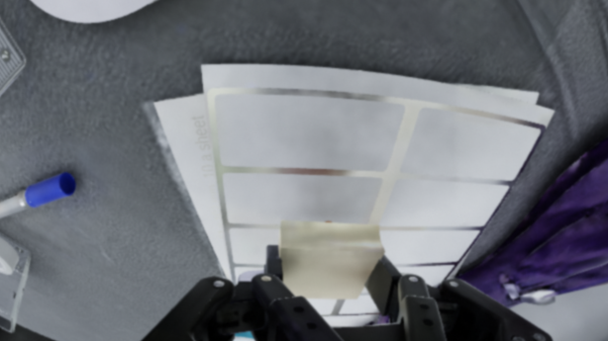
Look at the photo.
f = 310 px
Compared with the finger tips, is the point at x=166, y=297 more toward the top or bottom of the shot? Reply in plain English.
The point at x=166, y=297 is nearer the bottom of the shot than the finger tips.
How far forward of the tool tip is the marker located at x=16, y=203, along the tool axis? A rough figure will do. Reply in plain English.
In the gripper's forward direction, the gap from the tips to the marker located at x=16, y=203 measures 1 inch.
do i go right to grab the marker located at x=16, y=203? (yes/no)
No
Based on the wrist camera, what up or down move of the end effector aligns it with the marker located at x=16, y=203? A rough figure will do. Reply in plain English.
In the wrist view, the vertical jog that puts the tool tip in line with the marker located at x=16, y=203 is 1 inch up.
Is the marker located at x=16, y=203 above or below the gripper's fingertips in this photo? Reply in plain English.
The marker located at x=16, y=203 appears above the gripper's fingertips in the photo.
